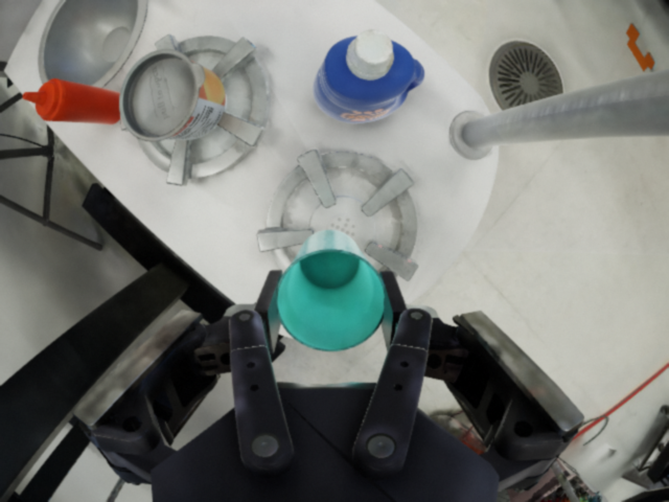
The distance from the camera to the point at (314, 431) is 7 cm.
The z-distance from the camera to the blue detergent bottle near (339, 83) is 17 cm.
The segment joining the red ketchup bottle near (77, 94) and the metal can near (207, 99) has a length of 12 cm.
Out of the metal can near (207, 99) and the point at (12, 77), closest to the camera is the metal can near (207, 99).
